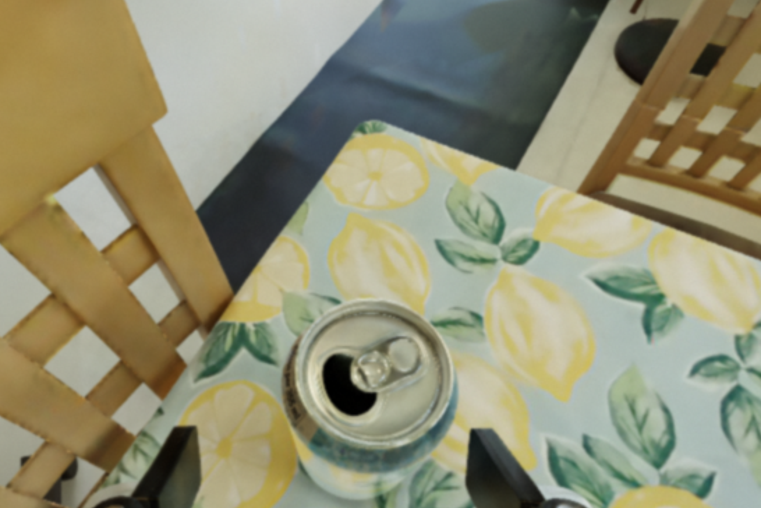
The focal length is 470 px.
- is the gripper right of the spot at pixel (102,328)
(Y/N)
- Y.
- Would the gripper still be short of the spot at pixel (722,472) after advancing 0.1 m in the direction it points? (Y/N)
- N.
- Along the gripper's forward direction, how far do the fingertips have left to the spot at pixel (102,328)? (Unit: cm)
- About 10 cm.
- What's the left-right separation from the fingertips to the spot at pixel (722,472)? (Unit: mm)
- 218 mm to the right, more or less.
